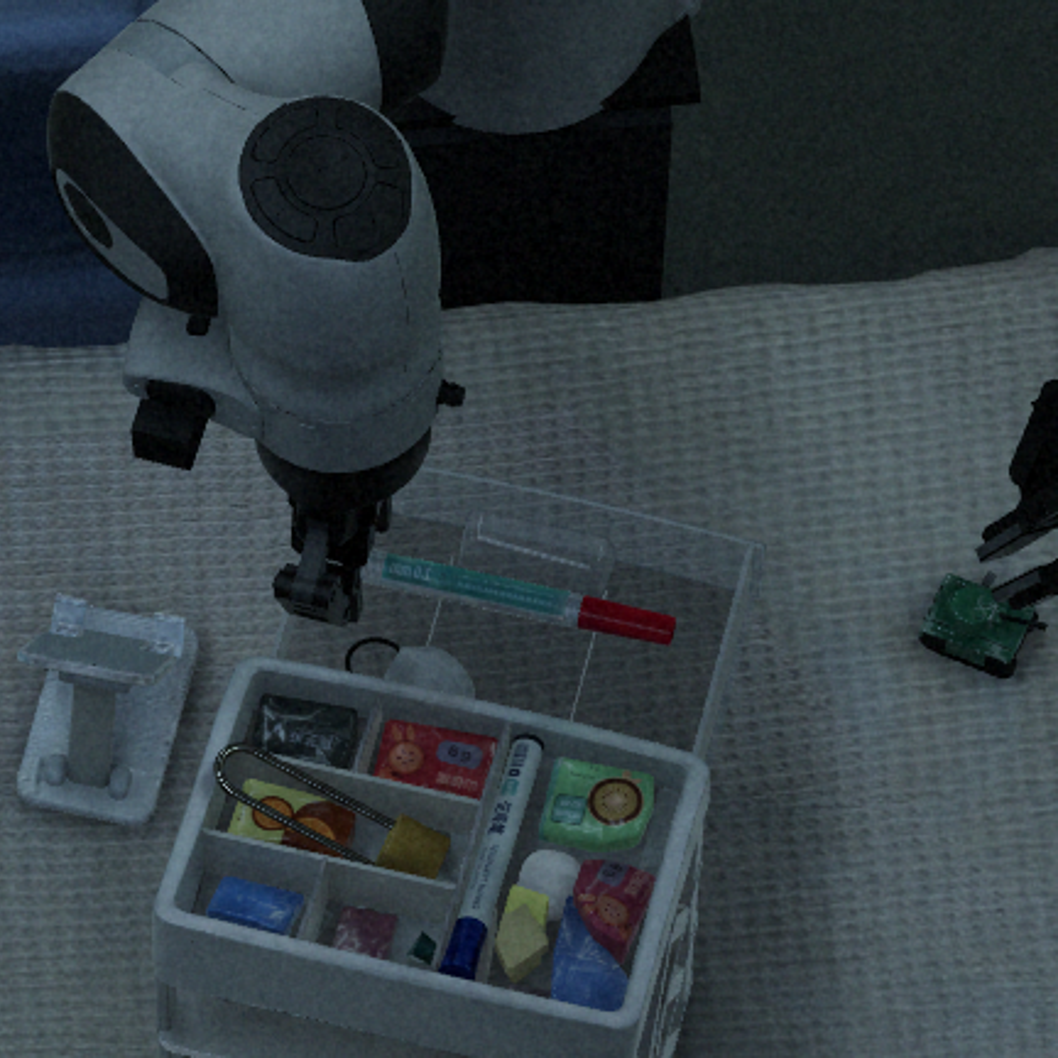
the white phone stand @ 94,677 breadth: 0.07 m.
